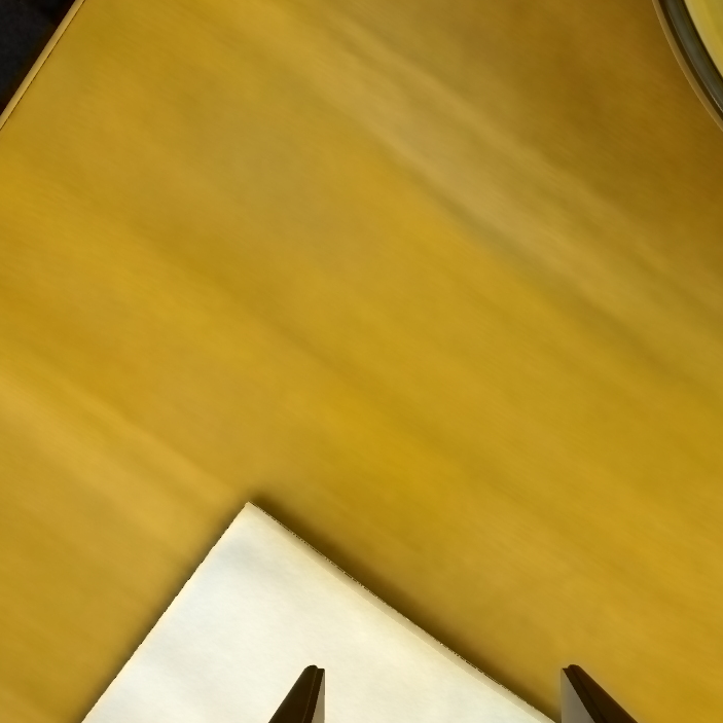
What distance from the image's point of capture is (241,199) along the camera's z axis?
0.19 m

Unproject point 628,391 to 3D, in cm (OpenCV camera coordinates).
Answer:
(8.2, 0.9, 19.1)

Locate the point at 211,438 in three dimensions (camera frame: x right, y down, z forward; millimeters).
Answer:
(-45, 23, 196)

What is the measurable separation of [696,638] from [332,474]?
12.4 cm

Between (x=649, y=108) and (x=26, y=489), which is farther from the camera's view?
(x=26, y=489)

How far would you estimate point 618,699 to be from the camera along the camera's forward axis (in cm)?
20.4

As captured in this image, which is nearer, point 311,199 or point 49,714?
point 311,199

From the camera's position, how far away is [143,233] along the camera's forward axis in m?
0.19

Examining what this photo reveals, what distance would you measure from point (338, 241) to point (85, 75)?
88mm

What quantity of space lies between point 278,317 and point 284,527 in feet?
0.21

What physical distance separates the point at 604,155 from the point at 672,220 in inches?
1.12

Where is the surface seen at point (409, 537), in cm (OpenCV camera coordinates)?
(1.5, 5.3, 19.9)

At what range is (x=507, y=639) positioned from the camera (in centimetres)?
20.2

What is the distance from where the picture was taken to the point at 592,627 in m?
0.20

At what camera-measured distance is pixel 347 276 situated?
0.618ft

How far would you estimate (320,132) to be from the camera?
0.18 meters

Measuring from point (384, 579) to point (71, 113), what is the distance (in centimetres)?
16.8

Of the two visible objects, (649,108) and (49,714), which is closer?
(649,108)

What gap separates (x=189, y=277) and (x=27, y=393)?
0.06m

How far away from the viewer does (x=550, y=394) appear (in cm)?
19.2

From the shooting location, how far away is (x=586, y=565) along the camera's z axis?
0.20m
